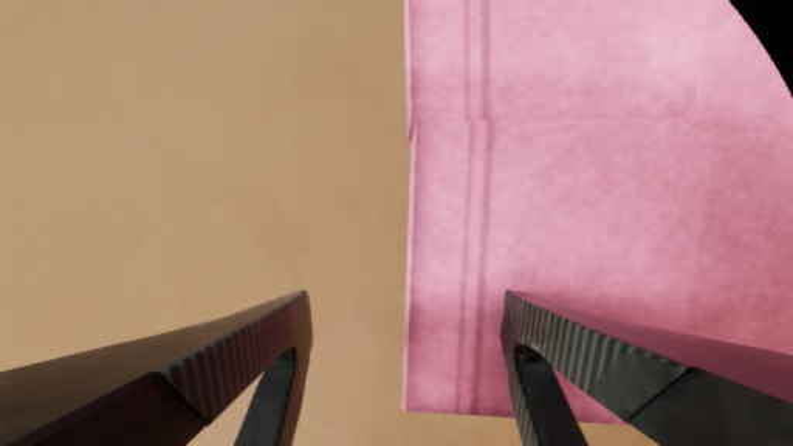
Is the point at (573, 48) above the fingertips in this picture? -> Yep.
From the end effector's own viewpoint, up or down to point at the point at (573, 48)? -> Up, in the camera frame.
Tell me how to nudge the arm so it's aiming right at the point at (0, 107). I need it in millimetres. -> Move 270 mm to the left and 32 mm up.
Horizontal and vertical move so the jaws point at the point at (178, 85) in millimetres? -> I'd say 166 mm to the left and 45 mm up.
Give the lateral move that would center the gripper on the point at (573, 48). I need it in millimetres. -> 39 mm to the right, approximately.
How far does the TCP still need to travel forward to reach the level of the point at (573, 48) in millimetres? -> The point at (573, 48): 19 mm.
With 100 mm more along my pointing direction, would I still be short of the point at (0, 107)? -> Yep.
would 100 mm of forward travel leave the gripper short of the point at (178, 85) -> Yep.
